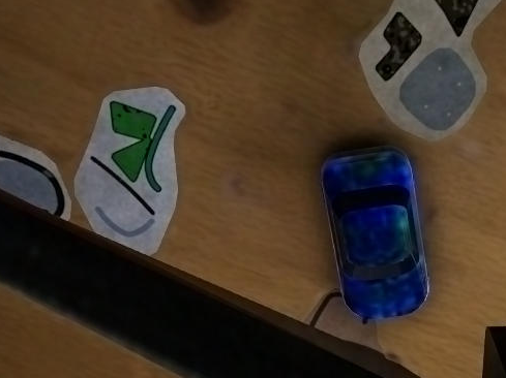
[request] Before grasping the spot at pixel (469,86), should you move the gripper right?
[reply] Yes
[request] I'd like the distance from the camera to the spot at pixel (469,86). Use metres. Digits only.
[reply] 0.260
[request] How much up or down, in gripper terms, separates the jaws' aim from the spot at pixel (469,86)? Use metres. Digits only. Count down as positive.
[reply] -0.050
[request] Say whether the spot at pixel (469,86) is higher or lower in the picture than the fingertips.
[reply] Higher
